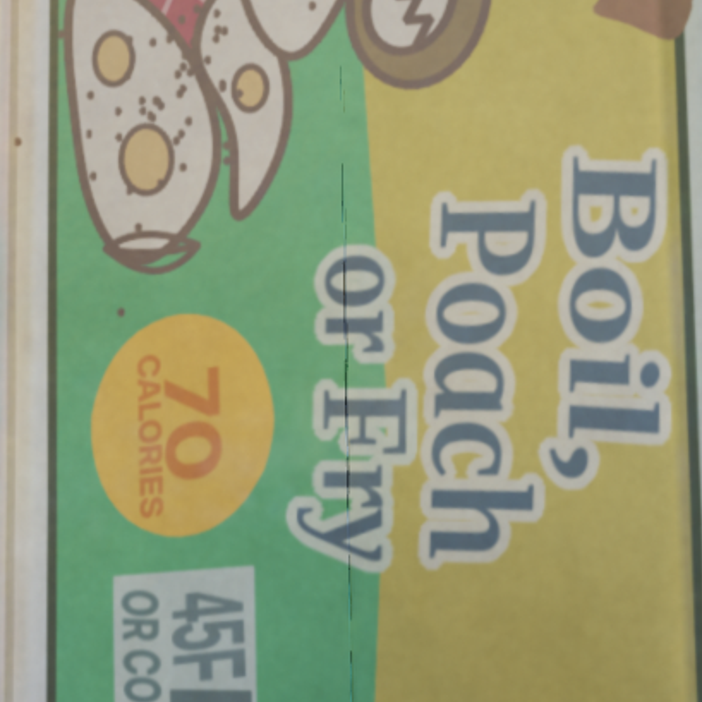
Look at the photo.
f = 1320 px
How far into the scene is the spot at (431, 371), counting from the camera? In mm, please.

143 mm.

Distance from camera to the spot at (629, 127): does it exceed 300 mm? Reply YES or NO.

NO.

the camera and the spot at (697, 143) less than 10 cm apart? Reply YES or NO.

NO.

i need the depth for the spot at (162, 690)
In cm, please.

14.5 cm.

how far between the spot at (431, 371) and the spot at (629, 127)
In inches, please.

1.3 in.

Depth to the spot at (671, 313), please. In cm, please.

14.0 cm.

